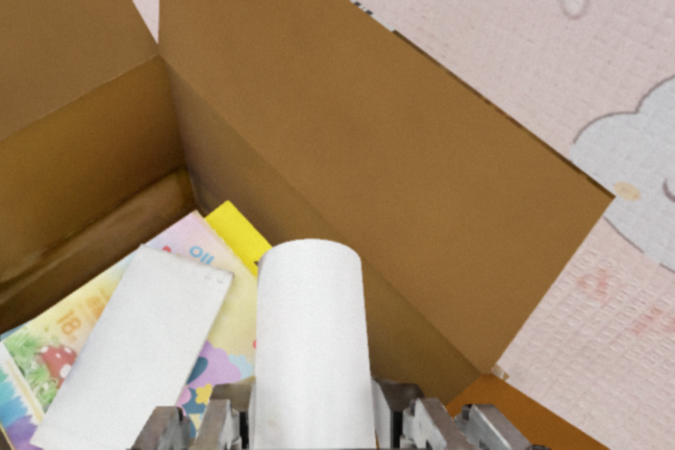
(1) I need the approach-axis distance from the fingertips to the white rectangular slab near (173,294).
Solution: 146 millimetres
(2) Does reaching the white rectangular slab mean moving the hand left or right?
Solution: left
